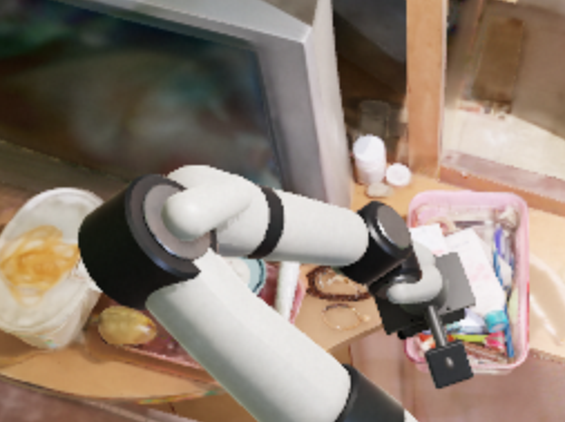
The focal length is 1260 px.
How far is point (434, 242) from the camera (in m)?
1.55
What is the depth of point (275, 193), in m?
1.07
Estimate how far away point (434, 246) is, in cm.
154.8
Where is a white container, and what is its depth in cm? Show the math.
Pixel: (32, 295)
Opposite edges: (15, 334), (87, 190)
Span in pixels = √((87 − 15)² + (334 − 190)²) = 161 px
True span ≈ 20.0 cm
Depth = focal length × true span / span in pixels = 1260 × 20.0 / 161 = 156.5 cm
